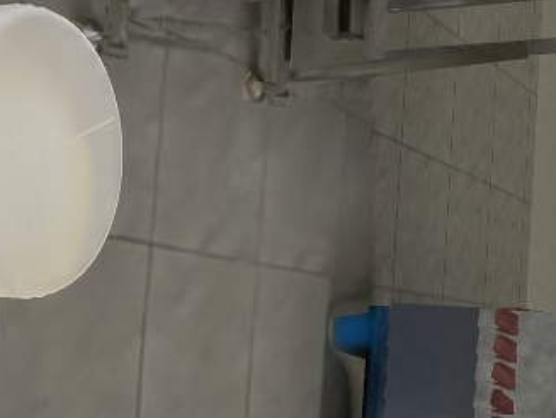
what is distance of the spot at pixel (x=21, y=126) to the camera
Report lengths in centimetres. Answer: roughly 10.8 cm
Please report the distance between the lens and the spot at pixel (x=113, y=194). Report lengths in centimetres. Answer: roughly 12.3 cm
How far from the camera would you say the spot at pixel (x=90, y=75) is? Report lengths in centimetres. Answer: roughly 11.9 cm
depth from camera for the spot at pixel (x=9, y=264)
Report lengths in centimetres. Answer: roughly 10.7 cm
